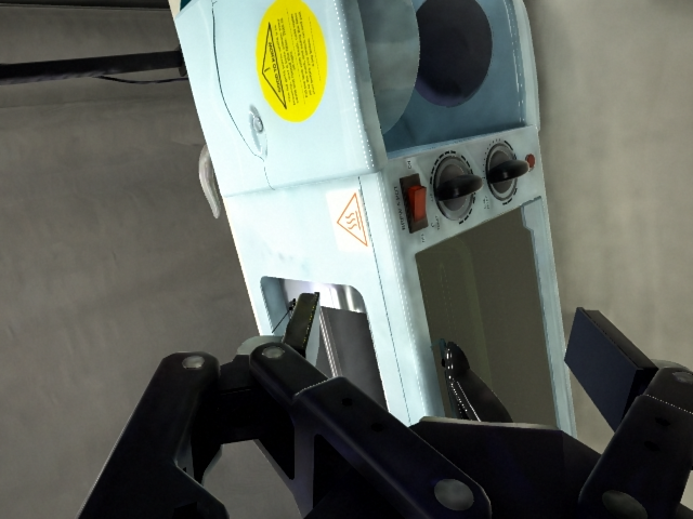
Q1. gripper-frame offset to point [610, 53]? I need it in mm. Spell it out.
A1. right: one hundred forty millimetres; up: one hundred millimetres; forward: two hundred seven millimetres

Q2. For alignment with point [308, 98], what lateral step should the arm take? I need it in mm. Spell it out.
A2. left: sixty-two millimetres

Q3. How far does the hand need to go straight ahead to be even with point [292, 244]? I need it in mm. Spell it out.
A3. one hundred fifty millimetres

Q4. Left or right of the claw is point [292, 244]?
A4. left

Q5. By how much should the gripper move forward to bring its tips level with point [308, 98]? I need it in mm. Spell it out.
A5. one hundred seventeen millimetres

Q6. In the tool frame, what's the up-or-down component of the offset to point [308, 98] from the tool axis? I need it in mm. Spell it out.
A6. up: seventy-two millimetres

